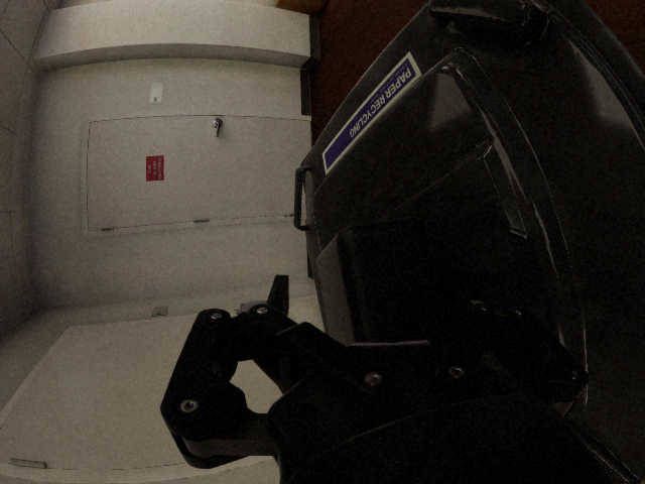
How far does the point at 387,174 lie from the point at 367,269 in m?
0.12

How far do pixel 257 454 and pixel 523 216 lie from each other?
0.537ft

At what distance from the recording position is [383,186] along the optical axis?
23.2 centimetres

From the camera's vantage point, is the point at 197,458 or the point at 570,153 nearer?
the point at 197,458

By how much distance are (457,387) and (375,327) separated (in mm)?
63

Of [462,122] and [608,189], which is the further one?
[462,122]

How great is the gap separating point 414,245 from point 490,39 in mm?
157

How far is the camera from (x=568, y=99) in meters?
0.10

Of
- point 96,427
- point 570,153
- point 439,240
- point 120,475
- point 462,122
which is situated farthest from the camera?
point 96,427

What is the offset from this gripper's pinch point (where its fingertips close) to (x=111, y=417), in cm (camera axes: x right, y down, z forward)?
(-71.7, 55.2, 45.3)

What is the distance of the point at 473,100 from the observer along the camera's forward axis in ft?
0.48

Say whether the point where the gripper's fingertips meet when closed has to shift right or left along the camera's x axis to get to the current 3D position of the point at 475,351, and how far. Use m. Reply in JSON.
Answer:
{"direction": "right", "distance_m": 0.027}

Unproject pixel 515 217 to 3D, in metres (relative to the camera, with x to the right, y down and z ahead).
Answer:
(0.107, -0.014, 0.132)

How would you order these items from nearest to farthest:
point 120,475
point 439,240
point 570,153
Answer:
1. point 570,153
2. point 439,240
3. point 120,475

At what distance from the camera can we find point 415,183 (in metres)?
0.20

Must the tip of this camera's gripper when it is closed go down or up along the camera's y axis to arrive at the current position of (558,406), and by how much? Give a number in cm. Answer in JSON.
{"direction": "down", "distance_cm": 3.3}

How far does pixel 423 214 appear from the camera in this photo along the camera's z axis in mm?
192

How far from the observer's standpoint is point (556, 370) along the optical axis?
69mm

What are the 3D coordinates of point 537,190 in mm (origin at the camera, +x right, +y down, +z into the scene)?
(121, -29, 126)

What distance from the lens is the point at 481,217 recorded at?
0.15 metres

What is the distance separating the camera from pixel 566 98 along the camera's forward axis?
0.342ft

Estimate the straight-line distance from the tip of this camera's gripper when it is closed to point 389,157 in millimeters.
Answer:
111

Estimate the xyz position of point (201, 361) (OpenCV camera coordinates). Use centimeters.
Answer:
(-3.8, 3.7, 7.8)

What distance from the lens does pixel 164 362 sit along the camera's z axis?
1047 mm

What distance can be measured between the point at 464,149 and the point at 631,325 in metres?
0.15

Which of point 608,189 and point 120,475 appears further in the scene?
point 120,475

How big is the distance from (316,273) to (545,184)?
1.062 feet
